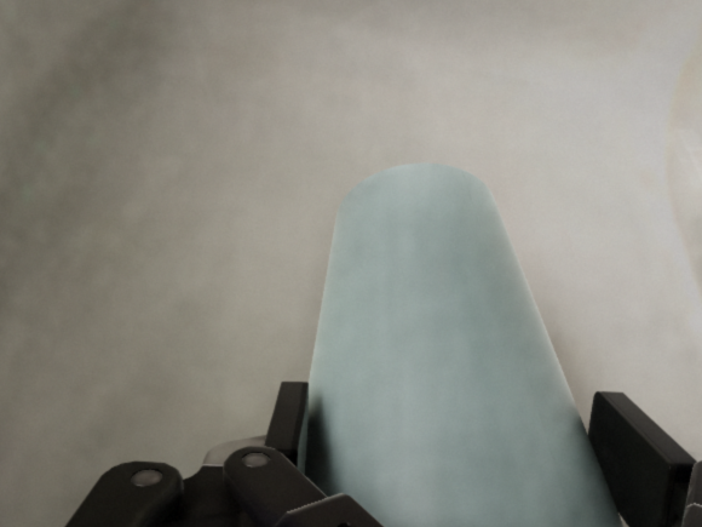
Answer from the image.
**Question:** Okay, point 351,208 versus point 197,213: which one's closer to the camera? Reply in plain English.
**Answer:** Out of point 351,208 and point 197,213, closest to the camera is point 351,208.

**Question:** depth from camera for point 386,33
Answer in m. Reply in plain English.
**Answer:** Point 386,33 appears at a camera distance of 0.298 m.

**Question:** depth of point 19,34
Answer in m. Reply in plain English.
**Answer:** From the lens, point 19,34 is about 0.255 m away.

**Question:** Relative to the camera, is point 36,22 nearer than point 332,462? Answer yes or no.
**Answer:** no

